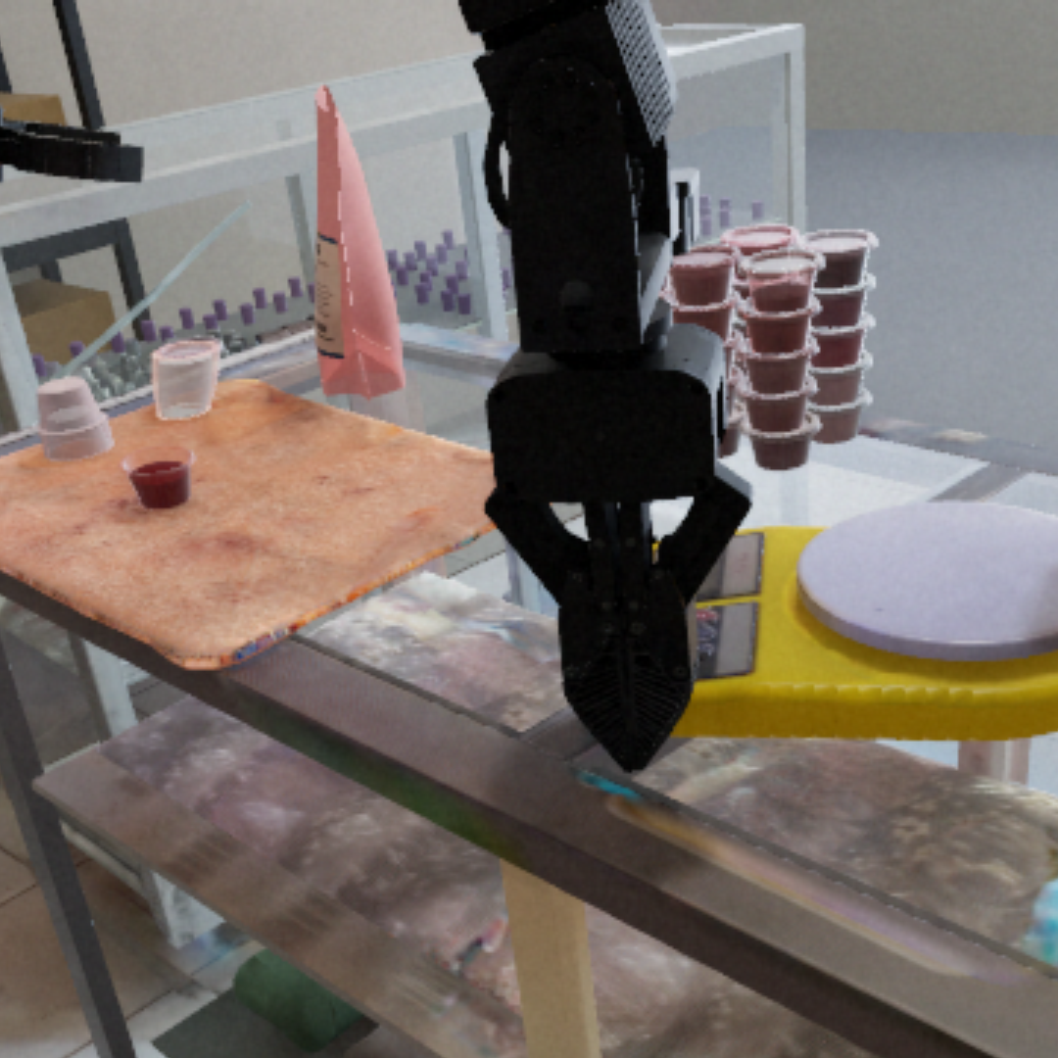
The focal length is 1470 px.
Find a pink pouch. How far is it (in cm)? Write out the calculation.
Location: (371, 339)
Edges: (321, 85), (365, 396)
Size in the image = √((365 − 321)² + (396 − 85)²) = 314 px
Actual size ≈ 21.9 cm
Depth = focal length × actual size / size in the image = 1470 × 21.9 / 314 = 102.5 cm
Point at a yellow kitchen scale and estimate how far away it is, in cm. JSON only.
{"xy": [871, 601], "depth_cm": 63.1}
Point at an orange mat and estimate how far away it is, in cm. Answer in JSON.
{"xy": [333, 530], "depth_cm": 83.8}
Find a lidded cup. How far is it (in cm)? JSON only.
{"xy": [794, 283], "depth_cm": 80.3}
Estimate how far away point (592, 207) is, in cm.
44.9
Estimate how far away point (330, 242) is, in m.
0.994
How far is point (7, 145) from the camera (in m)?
1.077
